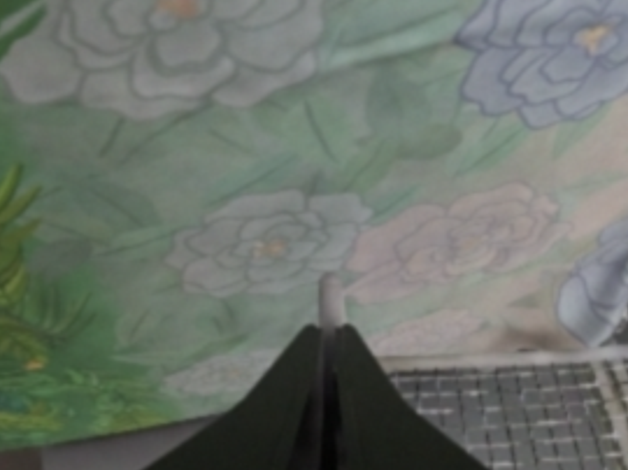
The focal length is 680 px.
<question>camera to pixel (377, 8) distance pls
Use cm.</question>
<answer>18.6 centimeters</answer>
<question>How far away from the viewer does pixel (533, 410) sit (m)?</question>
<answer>0.581 meters</answer>
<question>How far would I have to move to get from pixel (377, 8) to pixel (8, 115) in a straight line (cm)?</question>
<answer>11.3 centimeters</answer>
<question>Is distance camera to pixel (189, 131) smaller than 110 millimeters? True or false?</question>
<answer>false</answer>
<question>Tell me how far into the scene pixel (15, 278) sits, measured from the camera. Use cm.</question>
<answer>27.0 centimeters</answer>
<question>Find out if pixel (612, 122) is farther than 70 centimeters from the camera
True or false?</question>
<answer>false</answer>
